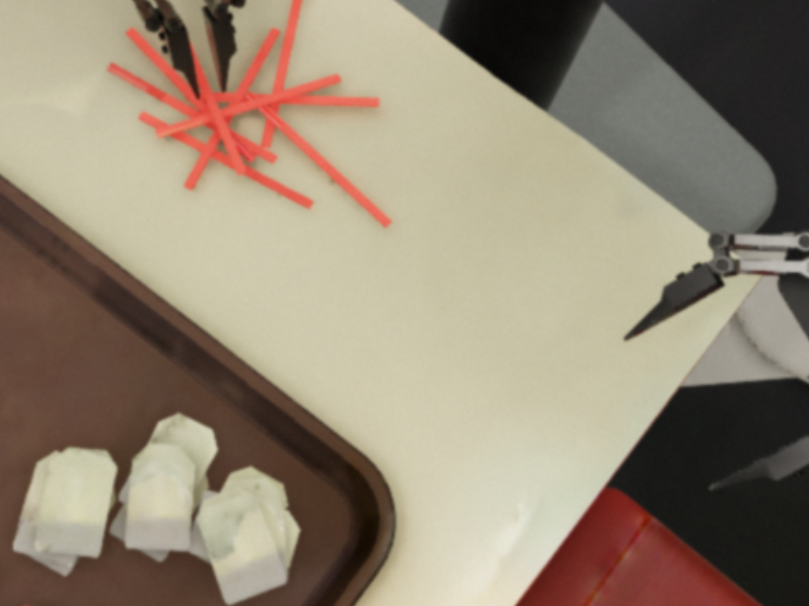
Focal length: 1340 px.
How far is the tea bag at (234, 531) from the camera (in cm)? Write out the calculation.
Actual span ~ 6.1 cm
Endpoints: (221, 493), (257, 594)
Span in pixels = sqrt((257 - 221)**2 + (594 - 493)**2) = 107 px
Depth = focal length * actual span / span in pixels = 1340 * 6.1 / 107 = 76.4 cm
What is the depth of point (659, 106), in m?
1.584
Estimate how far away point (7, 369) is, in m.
0.812
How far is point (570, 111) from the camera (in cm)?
156.9
